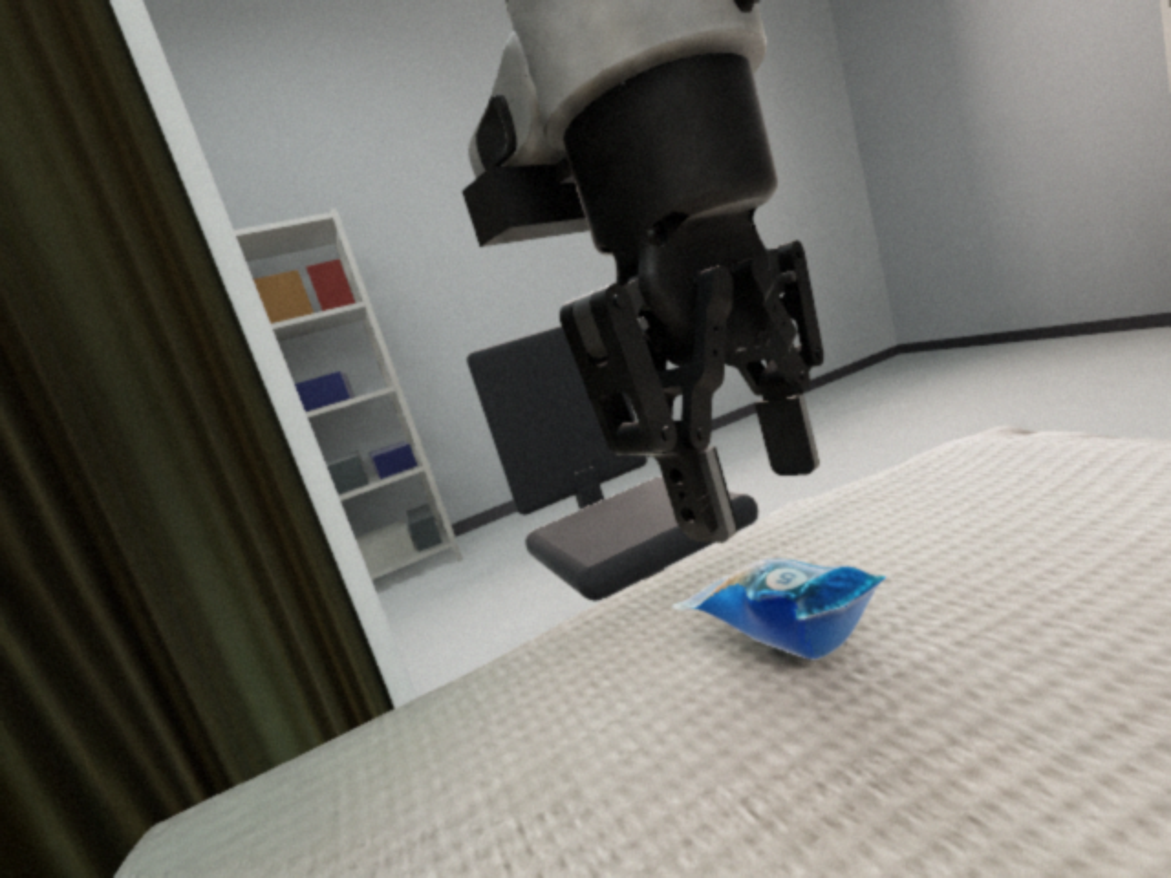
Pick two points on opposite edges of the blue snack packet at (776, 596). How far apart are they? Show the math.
Physical span ≈ 3.9 cm
Edge pixels: (764, 643), (787, 559)
Apparent span = √((787 - 764)² + (643 - 559)²) = 87 px
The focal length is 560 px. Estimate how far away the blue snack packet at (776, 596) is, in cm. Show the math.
Distance from the camera = focal length × physical span / apparent span = 560 × 3.9 / 87 = 25.1 cm
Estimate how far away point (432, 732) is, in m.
0.280
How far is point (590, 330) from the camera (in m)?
0.189
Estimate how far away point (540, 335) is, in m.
1.440
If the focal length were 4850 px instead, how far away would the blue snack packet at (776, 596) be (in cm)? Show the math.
Distance from the camera = focal length × physical span / apparent span = 4850 × 3.9 / 87 = 217.4 cm
